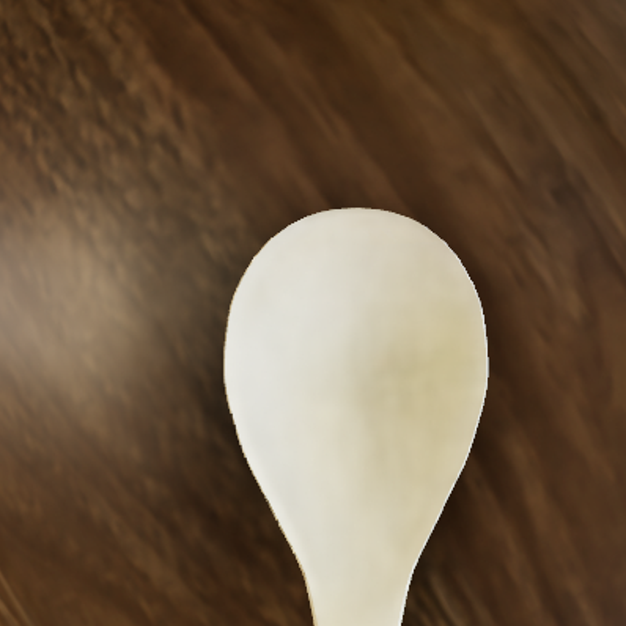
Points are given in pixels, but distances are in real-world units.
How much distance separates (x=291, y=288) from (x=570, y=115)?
0.06m

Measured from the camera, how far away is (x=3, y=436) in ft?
0.28

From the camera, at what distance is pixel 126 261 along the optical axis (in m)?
0.09

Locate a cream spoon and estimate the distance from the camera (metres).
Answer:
[365, 408], 0.081 metres

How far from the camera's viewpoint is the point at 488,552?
8.0 cm

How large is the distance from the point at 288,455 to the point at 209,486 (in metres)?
0.02

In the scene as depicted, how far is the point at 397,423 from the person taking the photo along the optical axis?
7.9cm

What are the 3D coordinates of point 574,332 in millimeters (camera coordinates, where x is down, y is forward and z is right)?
(2, 83, 43)

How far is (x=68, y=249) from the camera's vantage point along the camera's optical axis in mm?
90

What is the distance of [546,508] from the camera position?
8.0 centimetres

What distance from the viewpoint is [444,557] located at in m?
0.08

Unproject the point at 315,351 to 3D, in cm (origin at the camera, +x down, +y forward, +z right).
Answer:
(0.6, 8.2, 0.0)

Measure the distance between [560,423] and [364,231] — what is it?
0.04m

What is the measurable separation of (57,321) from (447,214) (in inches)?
2.66

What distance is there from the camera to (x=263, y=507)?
0.08m
